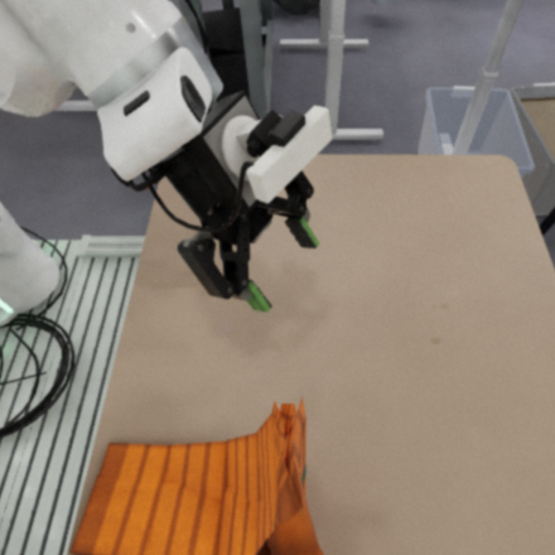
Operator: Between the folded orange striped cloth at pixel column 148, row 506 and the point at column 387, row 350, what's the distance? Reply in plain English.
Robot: It's about 33.3 cm.
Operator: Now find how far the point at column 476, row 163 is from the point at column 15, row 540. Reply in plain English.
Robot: They're about 89.6 cm apart.
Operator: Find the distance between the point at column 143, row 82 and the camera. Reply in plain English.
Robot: About 31.0 cm from the camera.
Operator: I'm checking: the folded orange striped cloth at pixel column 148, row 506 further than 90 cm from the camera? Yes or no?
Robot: no
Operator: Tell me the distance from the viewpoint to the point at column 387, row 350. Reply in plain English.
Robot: 50.5 cm, roughly.
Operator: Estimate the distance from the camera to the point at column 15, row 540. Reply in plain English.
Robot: Its depth is about 48.5 cm.
